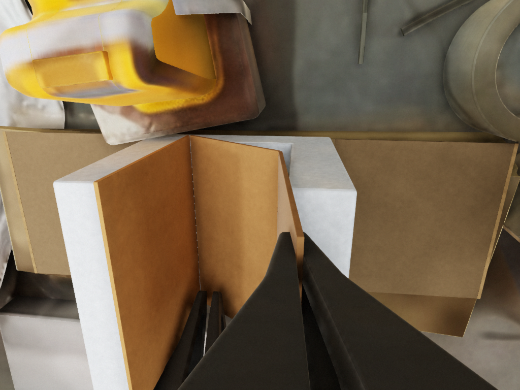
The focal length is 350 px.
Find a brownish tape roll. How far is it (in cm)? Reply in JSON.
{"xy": [494, 26], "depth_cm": 21.6}
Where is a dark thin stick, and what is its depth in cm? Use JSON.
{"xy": [430, 18], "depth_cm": 25.6}
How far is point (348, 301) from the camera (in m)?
0.071
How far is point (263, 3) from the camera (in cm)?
26.6
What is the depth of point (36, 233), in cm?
30.3
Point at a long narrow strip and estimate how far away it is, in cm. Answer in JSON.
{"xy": [362, 44], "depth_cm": 26.5}
